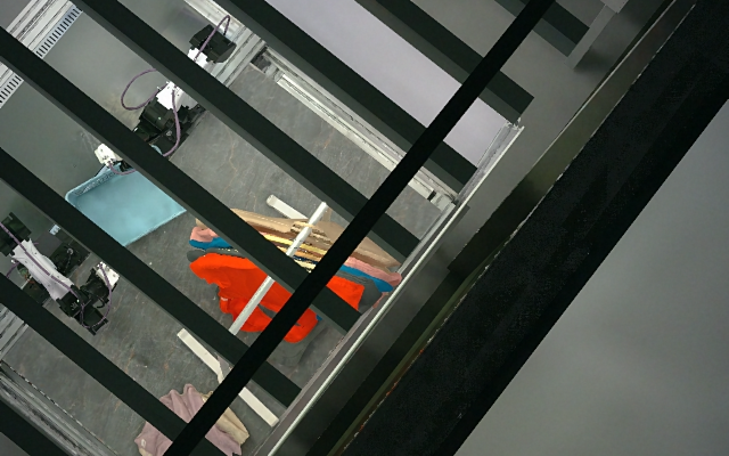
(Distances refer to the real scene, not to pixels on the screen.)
**Question:** Based on this photo, what's the distance between the spot at (55, 49) and the spot at (556, 55)?
**Answer:** 1.82 m or so.

**Question:** Camera distance of the spot at (556, 55)?
**Answer:** 5.45 m.

**Question:** Which is at less depth: the spot at (55, 49) or the spot at (572, 66)?
**Answer:** It's the spot at (55, 49).

**Question:** distance from the spot at (402, 90) to the spot at (572, 66)?
**Answer:** It's about 1.50 m.

**Question:** I want to know how far the spot at (168, 395) is from the camera.
**Answer:** Somewhere near 4.37 m.

**Question:** Say the depth of the spot at (402, 90).
**Answer:** I'd estimate 4.06 m.

